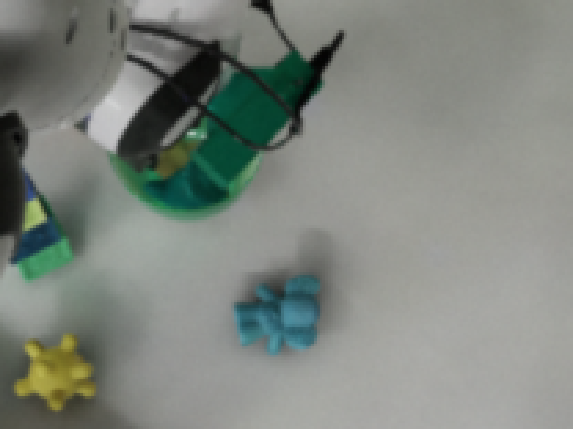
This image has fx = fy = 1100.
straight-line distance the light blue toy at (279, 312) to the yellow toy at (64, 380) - 21.3 cm
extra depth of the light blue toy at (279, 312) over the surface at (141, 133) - 27.2 cm
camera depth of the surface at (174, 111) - 78.0 cm
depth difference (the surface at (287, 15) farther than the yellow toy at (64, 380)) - 24.1 cm
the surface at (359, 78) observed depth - 120.2 cm
